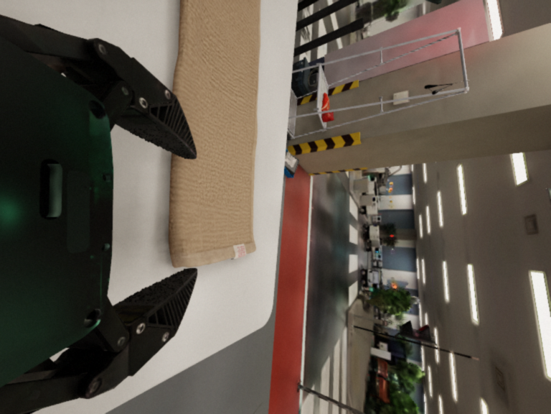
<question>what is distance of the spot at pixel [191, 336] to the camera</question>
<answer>25.1 centimeters</answer>
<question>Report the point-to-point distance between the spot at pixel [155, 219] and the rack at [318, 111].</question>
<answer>199.9 centimeters</answer>
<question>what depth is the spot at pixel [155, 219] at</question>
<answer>21.6 centimeters</answer>
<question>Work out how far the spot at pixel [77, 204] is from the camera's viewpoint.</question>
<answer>6.1 centimeters</answer>
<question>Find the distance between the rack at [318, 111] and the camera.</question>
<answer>189.9 centimeters</answer>
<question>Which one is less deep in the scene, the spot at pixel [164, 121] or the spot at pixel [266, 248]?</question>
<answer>the spot at pixel [164, 121]</answer>
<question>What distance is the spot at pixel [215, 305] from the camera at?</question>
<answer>28.7 centimeters</answer>
